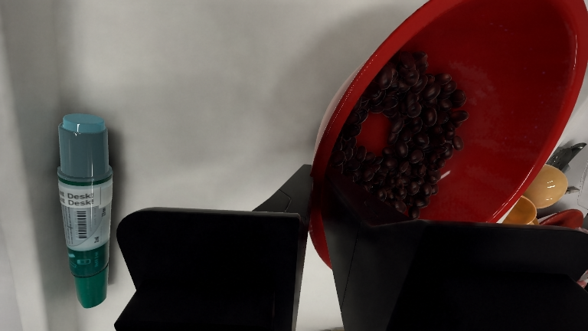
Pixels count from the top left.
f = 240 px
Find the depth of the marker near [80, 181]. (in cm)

Close to 12 cm.

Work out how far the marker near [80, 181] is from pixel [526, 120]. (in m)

They're about 0.26 m apart.

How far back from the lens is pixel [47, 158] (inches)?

It's roughly 5 in from the lens.

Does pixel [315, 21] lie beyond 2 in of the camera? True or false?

True

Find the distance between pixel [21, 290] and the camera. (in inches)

Somewhere near 5 in.

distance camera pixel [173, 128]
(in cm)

Looks like 15 cm.

